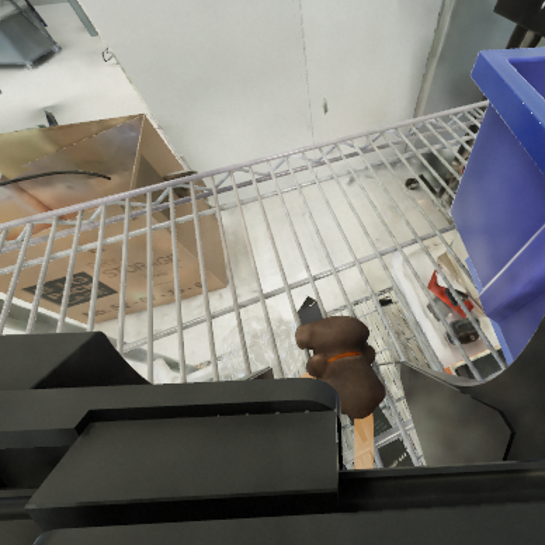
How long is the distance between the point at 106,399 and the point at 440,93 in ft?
4.19

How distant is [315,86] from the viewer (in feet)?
2.59

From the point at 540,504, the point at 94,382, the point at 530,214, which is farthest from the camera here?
the point at 530,214

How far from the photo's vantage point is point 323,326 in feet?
0.58

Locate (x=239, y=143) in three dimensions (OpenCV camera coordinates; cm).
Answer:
(-9.3, -48.0, 96.7)

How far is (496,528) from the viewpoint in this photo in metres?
0.02

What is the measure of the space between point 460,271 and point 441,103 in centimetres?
86.5

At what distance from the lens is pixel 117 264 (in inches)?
33.39

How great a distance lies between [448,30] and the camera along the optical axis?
633mm

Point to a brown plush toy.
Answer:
(337, 358)

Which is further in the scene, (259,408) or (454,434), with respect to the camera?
(454,434)

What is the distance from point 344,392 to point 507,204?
0.14m

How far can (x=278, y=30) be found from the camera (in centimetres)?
65.0

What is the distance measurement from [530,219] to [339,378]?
137 millimetres

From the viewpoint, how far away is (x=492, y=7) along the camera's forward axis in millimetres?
573

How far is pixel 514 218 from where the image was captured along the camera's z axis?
0.12 meters

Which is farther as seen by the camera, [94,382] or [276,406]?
[94,382]

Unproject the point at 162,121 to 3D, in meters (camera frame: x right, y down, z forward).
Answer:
(-0.307, -0.481, 0.873)
